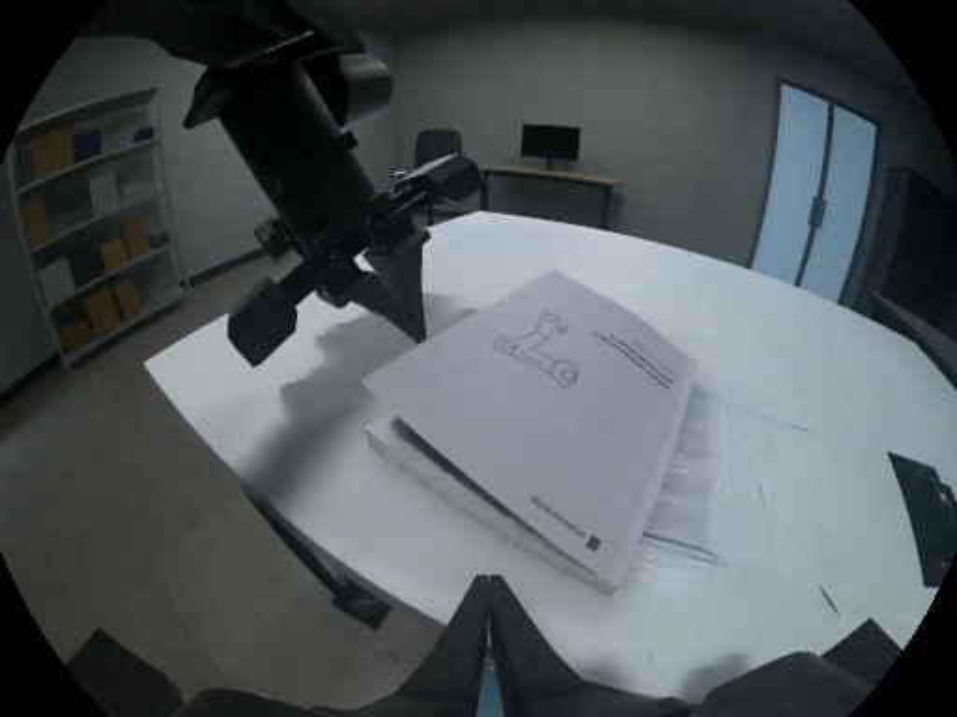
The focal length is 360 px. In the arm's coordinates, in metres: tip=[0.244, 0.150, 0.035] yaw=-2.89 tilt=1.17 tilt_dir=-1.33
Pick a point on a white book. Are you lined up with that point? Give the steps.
White book: at (550, 400)
Where the gripper would land, going straight down: (484, 608)
Offset right in the picture ≈ 0.036 m
Offset up in the picture ≈ 0.099 m
Picture right, in the arm's axes = (cos(yaw), sin(yaw)) = (cos(-2.89), sin(-2.89)) = (-0.969, -0.249)
Picture up, in the arm's axes = (-sin(yaw), cos(yaw)) = (0.249, -0.969)
Move = offset right × picture right + offset up × picture up = 0.036 × (-0.969, -0.249) + 0.099 × (0.249, -0.969) = (-0.010, -0.105) m
New position = tip + move = (0.244, 0.150) + (-0.010, -0.105) = (0.234, 0.045) m
Length of the move = √((-0.010)² + (-0.105)²) = 0.105 m
Lined up (within 0.02 m)? 0.105 ≥ 0.02, so no
